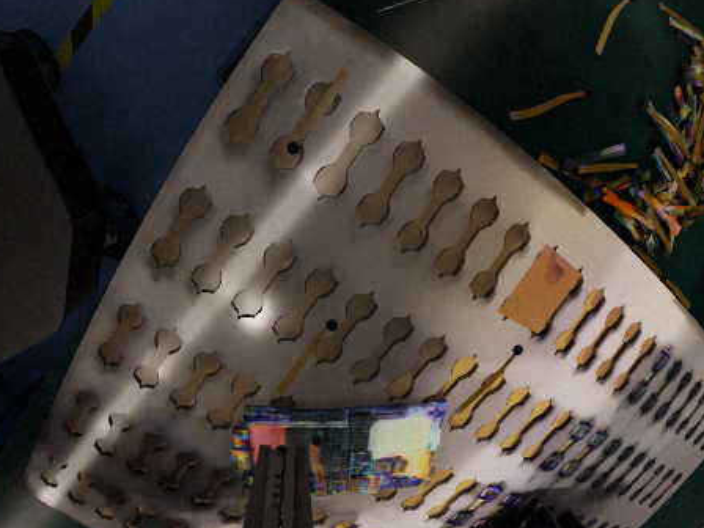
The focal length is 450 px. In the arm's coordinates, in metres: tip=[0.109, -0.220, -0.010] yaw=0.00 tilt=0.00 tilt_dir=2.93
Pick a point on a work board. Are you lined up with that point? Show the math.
Work board: at (239, 231)
Spot straight below the gripper: (285, 436)
Gap right in the image ≈ -0.013 m
Gap up in the image ≈ 0.073 m
Image right, in the arm's axes = (cos(yaw), sin(yaw)) = (cos(0.00), sin(0.00)) = (1.000, 0.000)
Image up, in the arm's axes = (-sin(yaw), cos(yaw)) = (0.000, 1.000)
Move = gap right × image right + gap up × image up = -0.013 × (1.000, 0.000) + 0.073 × (0.000, 1.000) = (-0.013, 0.073) m
Goal = tip + move = (0.109, -0.220) + (-0.013, 0.073) = (0.096, -0.147) m
Distance to move = √((-0.013)² + 0.073²) = 0.074 m
Lined up (within 0.02 m)? 0.074 ≥ 0.02, so no
